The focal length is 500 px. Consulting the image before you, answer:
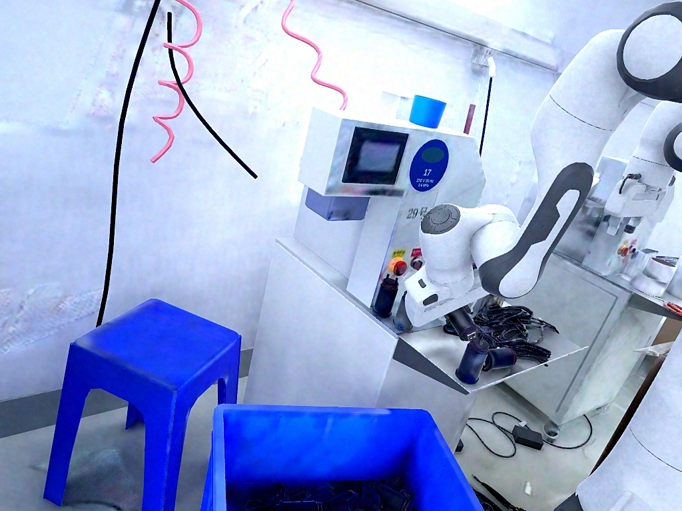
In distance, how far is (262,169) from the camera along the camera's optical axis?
61.95 inches

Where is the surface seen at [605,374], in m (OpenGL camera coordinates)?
(1.068, -0.481, -2.014)

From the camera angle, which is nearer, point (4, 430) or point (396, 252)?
point (396, 252)

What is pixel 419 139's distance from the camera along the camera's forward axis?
101.0 centimetres

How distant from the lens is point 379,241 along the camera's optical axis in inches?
43.85

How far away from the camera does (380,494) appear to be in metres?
1.000

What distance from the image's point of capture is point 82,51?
114.0cm

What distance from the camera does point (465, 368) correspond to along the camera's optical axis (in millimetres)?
947

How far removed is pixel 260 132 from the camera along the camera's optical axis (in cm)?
151.3

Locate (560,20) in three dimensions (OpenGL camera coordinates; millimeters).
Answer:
(960, 1030, -2178)

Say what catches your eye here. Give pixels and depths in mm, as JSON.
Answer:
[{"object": "blue plastic stool", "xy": [167, 366], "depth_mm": 1132}, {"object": "black hank", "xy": [515, 345], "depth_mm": 1109}, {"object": "dark cylinder", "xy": [473, 356], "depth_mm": 934}]

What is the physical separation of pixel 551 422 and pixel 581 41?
1739 mm

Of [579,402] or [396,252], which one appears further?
[579,402]

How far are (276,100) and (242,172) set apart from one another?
24.0 centimetres

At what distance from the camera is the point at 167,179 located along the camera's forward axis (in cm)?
139.7

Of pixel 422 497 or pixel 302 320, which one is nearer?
pixel 422 497

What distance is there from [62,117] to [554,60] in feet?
6.495

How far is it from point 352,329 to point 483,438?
41.63 inches
